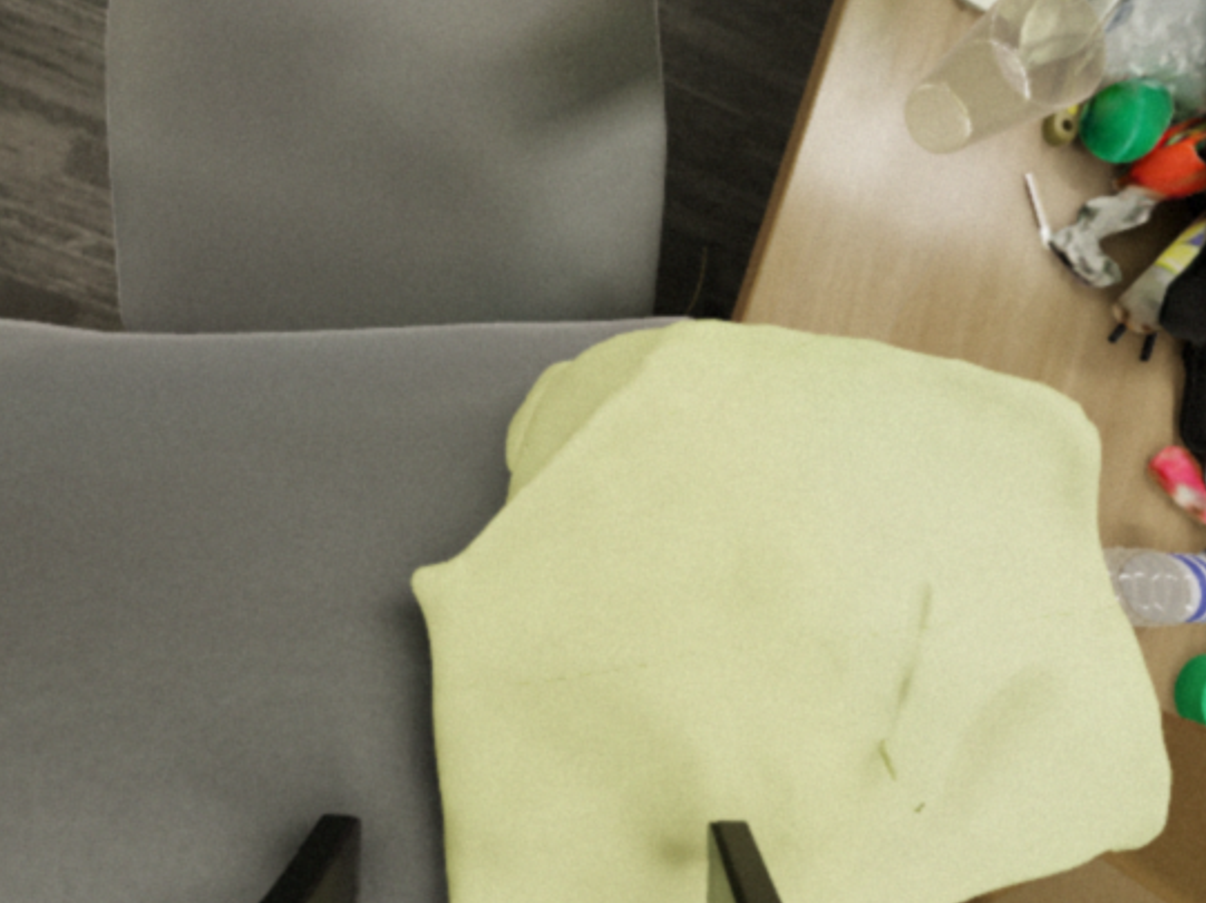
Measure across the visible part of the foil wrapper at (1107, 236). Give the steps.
True size ~ 9.1 cm
Edge pixels: (1068, 274), (1148, 198)
Size in pixels = sqrt((1148 - 1068)**2 + (274 - 198)**2) = 110 px
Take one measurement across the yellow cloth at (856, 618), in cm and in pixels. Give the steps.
True size ~ 14.9 cm
Edge pixels: (432, 665), (1113, 590)
Size in pixels = sqrt((1113 - 432)**2 + (665 - 590)**2) = 685 px
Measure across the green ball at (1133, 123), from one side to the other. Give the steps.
True size ~ 5.9 cm
Edge pixels: (1101, 91), (1154, 144)
Size in pixels = sqrt((1154 - 1101)**2 + (144 - 91)**2) = 75 px
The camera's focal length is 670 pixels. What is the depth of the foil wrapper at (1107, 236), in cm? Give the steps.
Depth = focal length * true size / size in pixels = 670 * 9.1 / 110 = 55.4 cm
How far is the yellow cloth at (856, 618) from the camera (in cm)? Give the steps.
Depth = focal length * true size / size in pixels = 670 * 14.9 / 685 = 14.6 cm
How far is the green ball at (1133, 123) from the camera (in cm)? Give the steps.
Depth = focal length * true size / size in pixels = 670 * 5.9 / 75 = 52.7 cm
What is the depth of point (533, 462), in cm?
17.7
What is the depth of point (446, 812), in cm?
12.2
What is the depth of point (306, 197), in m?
0.611
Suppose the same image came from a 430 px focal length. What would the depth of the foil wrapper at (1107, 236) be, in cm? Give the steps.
Depth = focal length * true size / size in pixels = 430 * 9.1 / 110 = 35.6 cm
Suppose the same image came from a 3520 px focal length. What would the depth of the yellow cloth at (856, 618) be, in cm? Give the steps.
Depth = focal length * true size / size in pixels = 3520 * 14.9 / 685 = 76.6 cm
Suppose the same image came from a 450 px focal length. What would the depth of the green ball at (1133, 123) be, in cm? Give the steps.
Depth = focal length * true size / size in pixels = 450 * 5.9 / 75 = 35.4 cm
